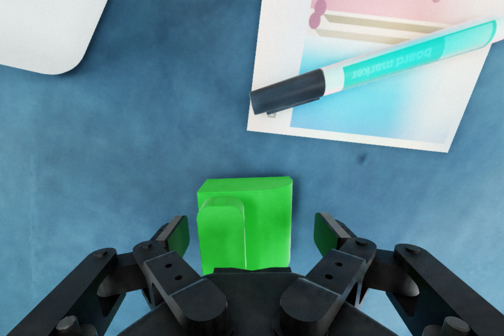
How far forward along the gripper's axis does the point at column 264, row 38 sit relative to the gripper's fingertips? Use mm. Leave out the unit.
21
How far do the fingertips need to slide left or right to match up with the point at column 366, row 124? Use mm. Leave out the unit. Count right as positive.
79
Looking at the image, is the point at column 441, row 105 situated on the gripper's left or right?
right
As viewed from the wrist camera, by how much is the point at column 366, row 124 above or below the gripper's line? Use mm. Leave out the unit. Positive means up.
66
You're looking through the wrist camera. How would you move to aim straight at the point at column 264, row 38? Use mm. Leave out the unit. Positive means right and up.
(7, 118)
